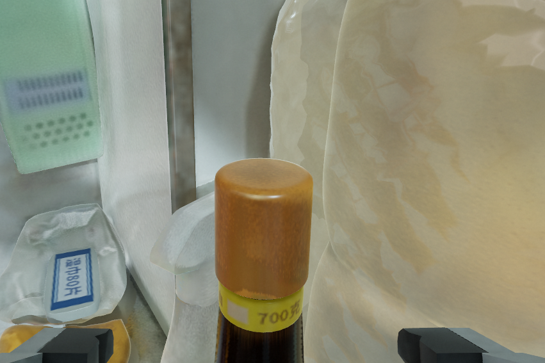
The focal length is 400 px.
Which way is the green grater at x=21, y=61, left or right of the gripper jaws?
Options: right | left
left

Which way is the clear plastic packet at x=42, y=288, left or right of the gripper jaws?
Options: right | left
left

Which way is point x=106, y=264, left or right of the gripper jaws?
Options: right | left
left

what move, relative to the hand itself, reaches the orange-brown capped bottle at x=280, y=242
Options: right by 1.0 centimetres; down by 2.3 centimetres; forward by 2.7 centimetres | right by 1.0 centimetres; up by 2.3 centimetres; forward by 2.7 centimetres
right by 1.0 centimetres; up by 2.3 centimetres; forward by 2.7 centimetres

